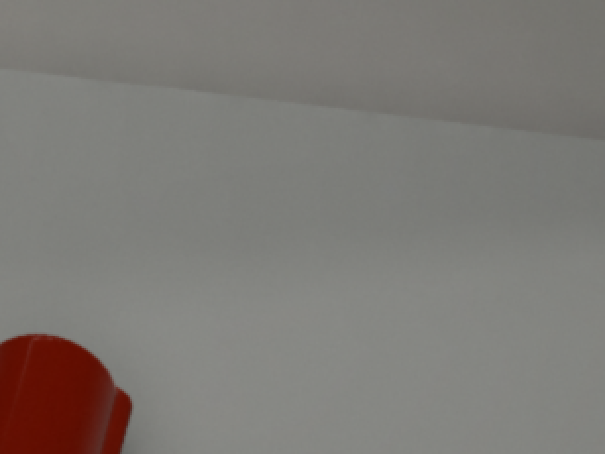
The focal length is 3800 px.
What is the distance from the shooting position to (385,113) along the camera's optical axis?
464mm

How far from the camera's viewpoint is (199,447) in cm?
40.6

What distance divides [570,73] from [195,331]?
0.075 metres

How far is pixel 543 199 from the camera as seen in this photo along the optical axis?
0.443 metres

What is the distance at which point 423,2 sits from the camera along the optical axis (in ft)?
1.584

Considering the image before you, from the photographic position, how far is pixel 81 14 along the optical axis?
1.565 feet

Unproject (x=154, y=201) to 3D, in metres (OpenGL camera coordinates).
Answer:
(-0.017, 0.003, -0.439)

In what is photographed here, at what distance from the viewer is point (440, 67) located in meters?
0.472

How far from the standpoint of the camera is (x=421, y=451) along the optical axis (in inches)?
16.06

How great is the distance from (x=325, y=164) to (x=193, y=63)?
3.2cm

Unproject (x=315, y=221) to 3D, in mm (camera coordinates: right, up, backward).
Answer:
(1, 1, -438)

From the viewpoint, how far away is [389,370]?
0.418 metres

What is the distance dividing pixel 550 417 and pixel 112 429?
0.050 metres

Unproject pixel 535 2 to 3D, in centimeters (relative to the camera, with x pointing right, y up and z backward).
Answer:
(3.0, 2.8, -48.4)

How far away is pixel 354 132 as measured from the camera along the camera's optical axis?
1.480 feet
